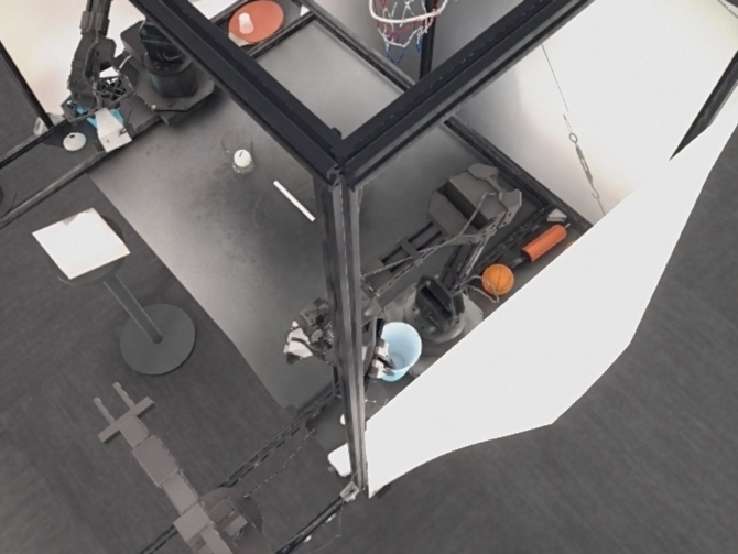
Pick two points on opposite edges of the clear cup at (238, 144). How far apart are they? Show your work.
Actual size ≈ 10.9 cm
Opposite edges: (230, 128), (251, 170)
Size in pixels = √((251 - 230)² + (170 - 128)²) = 47 px
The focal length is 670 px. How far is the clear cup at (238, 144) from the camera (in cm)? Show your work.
Depth = focal length · actual size / size in pixels = 670 · 10.9 / 47 = 155.4 cm
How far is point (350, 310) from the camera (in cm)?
57.0
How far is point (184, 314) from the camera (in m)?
2.284
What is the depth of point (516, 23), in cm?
38.4
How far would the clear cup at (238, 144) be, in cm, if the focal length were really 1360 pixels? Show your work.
Depth = focal length · actual size / size in pixels = 1360 · 10.9 / 47 = 315.4 cm
